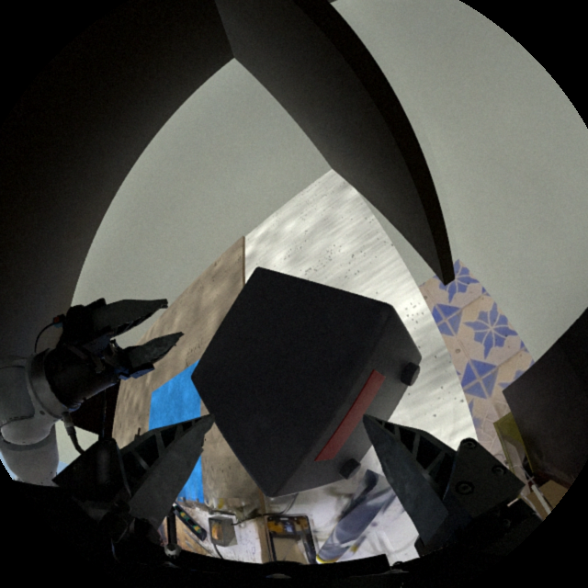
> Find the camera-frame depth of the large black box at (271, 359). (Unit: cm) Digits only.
19.1
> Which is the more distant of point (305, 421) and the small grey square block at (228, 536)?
small grey square block at (228, 536)
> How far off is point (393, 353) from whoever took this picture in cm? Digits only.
16.5
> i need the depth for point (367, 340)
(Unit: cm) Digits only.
14.6
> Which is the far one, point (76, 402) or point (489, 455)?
point (76, 402)
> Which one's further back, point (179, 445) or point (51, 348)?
point (51, 348)
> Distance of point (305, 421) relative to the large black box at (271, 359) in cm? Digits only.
6.4
